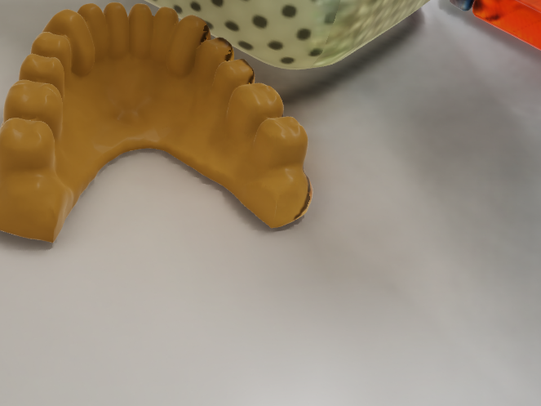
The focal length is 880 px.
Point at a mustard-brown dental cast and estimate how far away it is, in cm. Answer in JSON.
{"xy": [118, 72], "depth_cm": 19.0}
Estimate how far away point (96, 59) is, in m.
0.19
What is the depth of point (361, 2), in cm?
19.9
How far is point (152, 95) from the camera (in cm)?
19.4
